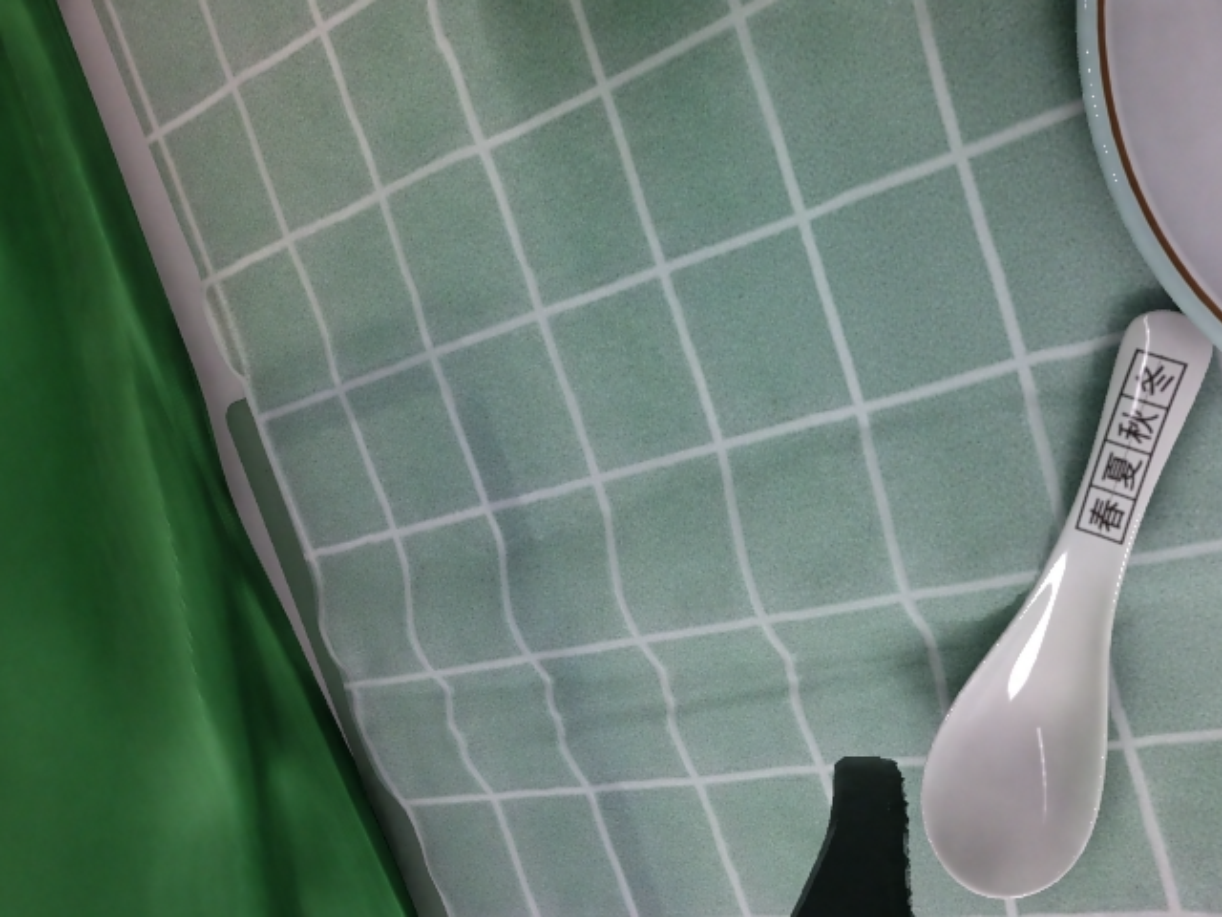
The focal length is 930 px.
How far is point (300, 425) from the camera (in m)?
0.295
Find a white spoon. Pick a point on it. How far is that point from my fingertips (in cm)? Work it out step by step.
Where the fingertips would meet: pixel (1154, 821), depth ≈ 11.0 cm
White spoon: pixel (1014, 747), depth ≈ 22.1 cm
Ahead = object depth − fingertip depth = 22.1 − 11.0 = 11.1 cm
Right of the fingertips ≈ 1.7 cm
Down from the fingertips ≈ 2.6 cm
Straight-line distance = √(ahead² + right² + down²) = √(11.1² + 1.7² + 2.6²) = 11.5 cm
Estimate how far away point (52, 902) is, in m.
0.250
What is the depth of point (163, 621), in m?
0.271
